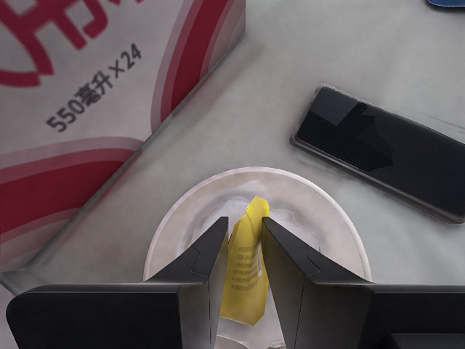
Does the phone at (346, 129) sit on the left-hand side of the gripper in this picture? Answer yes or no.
No.

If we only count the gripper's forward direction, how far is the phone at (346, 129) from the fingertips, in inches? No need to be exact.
4 inches.

